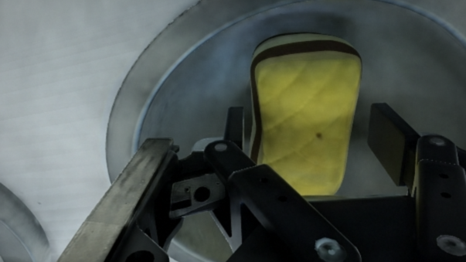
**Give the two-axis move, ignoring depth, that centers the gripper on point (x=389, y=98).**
Right by 1.9 in and up by 0.2 in

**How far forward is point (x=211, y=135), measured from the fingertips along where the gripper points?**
~0.7 in

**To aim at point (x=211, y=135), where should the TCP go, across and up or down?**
Left by 1.9 in and down by 0.7 in

